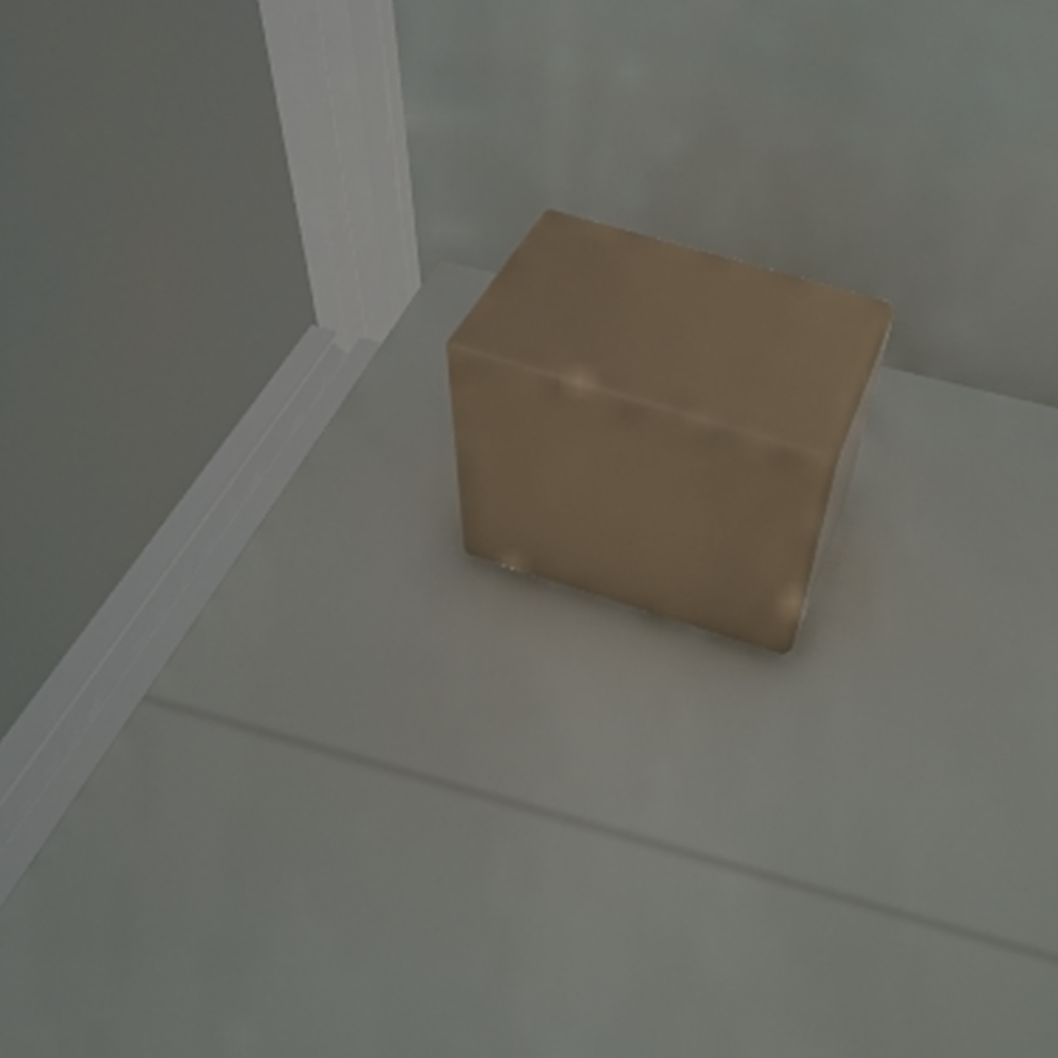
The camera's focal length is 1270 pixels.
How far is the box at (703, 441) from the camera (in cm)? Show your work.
Actual size ≈ 12.2 cm
Edges: (448, 371), (851, 482)
Size in pixels = √((851 − 448)² + (482 − 371)²) = 418 px
Distance from the camera = focal length × actual size / size in pixels = 1270 × 12.2 / 418 = 37.1 cm
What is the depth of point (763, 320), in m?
0.378
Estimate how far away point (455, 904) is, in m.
0.354
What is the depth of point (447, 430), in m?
0.471
